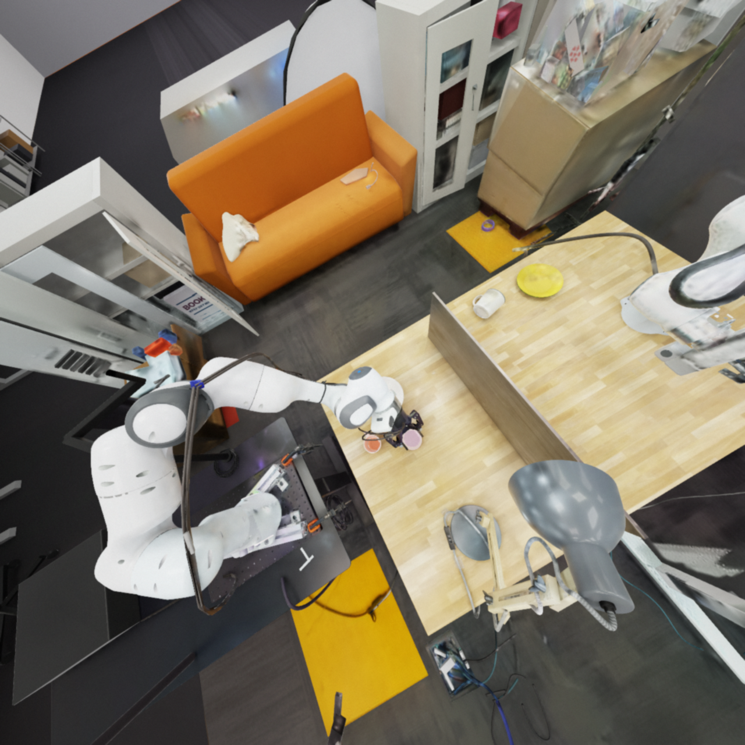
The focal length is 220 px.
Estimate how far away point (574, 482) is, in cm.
34.1
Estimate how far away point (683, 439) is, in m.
0.688
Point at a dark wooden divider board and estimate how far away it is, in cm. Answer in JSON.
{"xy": [520, 424], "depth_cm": 62.3}
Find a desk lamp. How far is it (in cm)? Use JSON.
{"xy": [567, 492], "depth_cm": 33.6}
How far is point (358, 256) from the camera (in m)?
2.129
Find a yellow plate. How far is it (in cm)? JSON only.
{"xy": [545, 280], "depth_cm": 93.1}
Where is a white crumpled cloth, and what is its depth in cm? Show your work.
Pixel: (233, 257)
Opposite edges: (222, 237), (259, 237)
Apparent span = 259 - 222 = 37 px
Actual span: about 28.6 cm
Depth = focal length * actual span / apparent span = 220 * 28.6 / 37 = 170.1 cm
